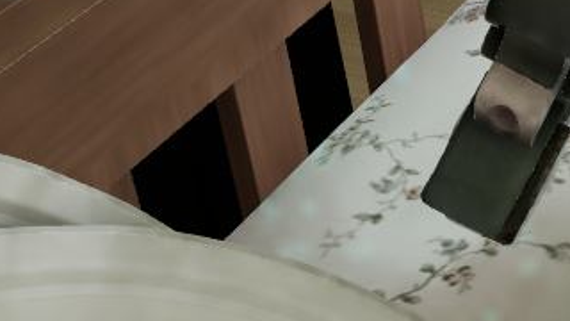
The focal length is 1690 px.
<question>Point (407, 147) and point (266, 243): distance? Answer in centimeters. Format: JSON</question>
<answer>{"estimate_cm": 7.3}</answer>
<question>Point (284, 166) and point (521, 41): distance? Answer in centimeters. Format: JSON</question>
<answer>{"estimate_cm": 29.7}</answer>
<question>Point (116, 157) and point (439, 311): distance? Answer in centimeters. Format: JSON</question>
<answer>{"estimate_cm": 13.3}</answer>
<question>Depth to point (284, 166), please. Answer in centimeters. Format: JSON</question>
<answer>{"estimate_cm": 68.2}</answer>
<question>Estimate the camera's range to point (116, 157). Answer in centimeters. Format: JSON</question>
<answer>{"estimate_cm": 59.4}</answer>
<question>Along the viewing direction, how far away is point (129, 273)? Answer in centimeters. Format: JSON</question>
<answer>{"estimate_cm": 42.0}</answer>
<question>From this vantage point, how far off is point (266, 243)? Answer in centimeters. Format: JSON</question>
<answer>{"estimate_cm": 59.5}</answer>
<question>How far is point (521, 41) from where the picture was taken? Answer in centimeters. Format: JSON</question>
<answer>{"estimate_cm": 39.3}</answer>
